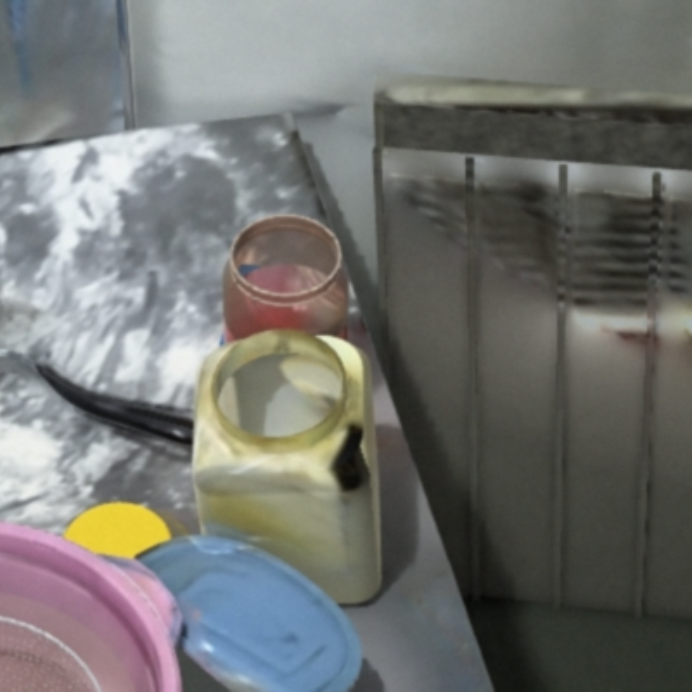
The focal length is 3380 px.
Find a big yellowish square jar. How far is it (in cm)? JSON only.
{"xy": [289, 478], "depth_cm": 275.1}
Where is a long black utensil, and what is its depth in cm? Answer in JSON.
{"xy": [139, 421], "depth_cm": 300.1}
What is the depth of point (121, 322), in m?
3.108
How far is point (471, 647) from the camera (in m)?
2.869
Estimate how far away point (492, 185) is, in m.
3.343
